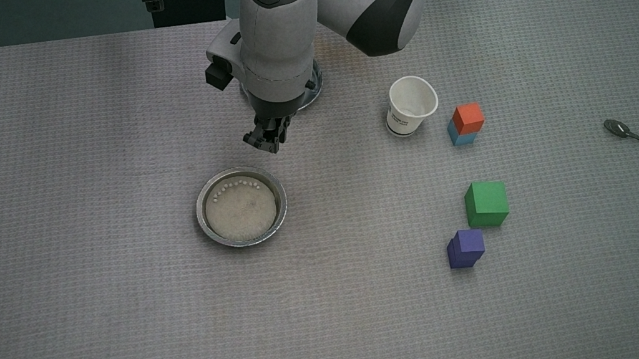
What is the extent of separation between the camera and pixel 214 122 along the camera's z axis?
1221mm

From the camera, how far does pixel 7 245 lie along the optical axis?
1104 mm

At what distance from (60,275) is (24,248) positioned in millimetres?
72

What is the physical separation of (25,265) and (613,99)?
999mm

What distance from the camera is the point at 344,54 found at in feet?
4.263

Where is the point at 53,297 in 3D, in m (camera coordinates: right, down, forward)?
(-0.385, 0.171, 1.071)

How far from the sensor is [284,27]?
2.587ft

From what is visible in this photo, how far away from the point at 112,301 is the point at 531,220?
65.3cm

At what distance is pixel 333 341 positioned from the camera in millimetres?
1064

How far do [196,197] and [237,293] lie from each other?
6.73 inches

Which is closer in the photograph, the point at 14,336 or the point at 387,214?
the point at 14,336

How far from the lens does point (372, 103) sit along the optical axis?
4.119 ft

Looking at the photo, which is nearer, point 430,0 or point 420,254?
point 420,254

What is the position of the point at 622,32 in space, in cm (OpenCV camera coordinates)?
(55.4, -26.9, 135.6)

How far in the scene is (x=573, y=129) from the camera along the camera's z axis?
1.253 metres

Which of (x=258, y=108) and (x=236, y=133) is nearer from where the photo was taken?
(x=258, y=108)

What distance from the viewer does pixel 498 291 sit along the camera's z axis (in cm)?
111.2
